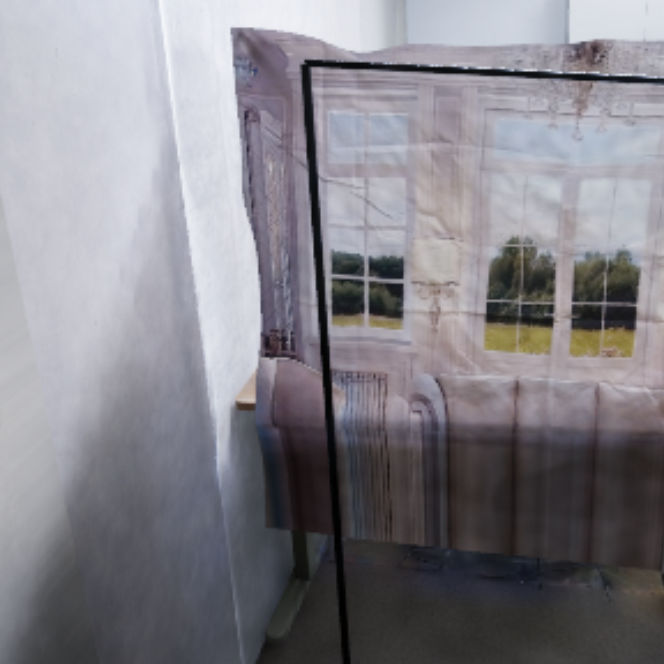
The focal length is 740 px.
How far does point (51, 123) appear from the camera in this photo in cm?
109.6

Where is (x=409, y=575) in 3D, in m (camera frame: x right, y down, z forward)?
(0.265, 0.808, 2.587)

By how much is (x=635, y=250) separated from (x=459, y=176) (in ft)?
1.413

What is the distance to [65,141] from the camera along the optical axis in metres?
1.133

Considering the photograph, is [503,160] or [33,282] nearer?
[33,282]

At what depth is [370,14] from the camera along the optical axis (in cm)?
345.6

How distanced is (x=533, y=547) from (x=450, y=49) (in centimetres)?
124.4

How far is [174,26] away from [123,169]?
443 millimetres

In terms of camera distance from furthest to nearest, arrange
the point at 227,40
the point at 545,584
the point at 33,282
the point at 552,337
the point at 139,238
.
the point at 545,584, the point at 227,40, the point at 552,337, the point at 139,238, the point at 33,282

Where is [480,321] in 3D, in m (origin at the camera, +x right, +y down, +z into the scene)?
(0.347, -0.027, 1.715)

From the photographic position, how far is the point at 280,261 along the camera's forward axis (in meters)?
1.738

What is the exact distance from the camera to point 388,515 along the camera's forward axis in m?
2.000

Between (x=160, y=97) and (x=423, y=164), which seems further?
(x=423, y=164)

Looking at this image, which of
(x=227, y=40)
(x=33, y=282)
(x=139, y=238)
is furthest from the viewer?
(x=227, y=40)

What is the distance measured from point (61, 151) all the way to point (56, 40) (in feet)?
0.534

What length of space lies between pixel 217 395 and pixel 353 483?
16.55 inches

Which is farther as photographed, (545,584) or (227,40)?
(545,584)

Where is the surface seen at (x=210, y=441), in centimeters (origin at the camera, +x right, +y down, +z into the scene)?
(-27.6, 24.7, 177.5)

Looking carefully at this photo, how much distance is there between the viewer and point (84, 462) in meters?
1.250

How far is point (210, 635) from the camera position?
72.49 inches

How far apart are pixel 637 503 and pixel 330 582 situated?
115.8cm

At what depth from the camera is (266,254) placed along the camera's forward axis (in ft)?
5.736

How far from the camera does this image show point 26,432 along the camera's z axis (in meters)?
1.091
